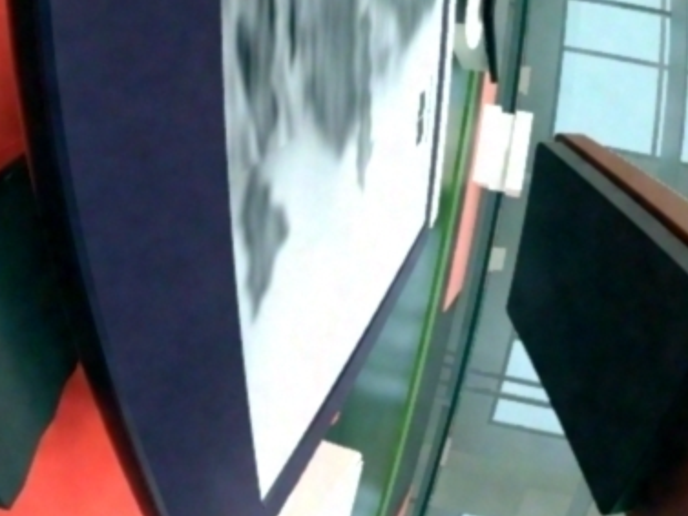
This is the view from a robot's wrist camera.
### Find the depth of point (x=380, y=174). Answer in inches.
5

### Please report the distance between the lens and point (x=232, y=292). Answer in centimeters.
6

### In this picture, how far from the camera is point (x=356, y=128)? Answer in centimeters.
10

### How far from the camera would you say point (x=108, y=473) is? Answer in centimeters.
11

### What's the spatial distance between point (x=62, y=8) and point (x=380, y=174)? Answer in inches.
4

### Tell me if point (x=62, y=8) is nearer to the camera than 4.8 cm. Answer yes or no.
yes

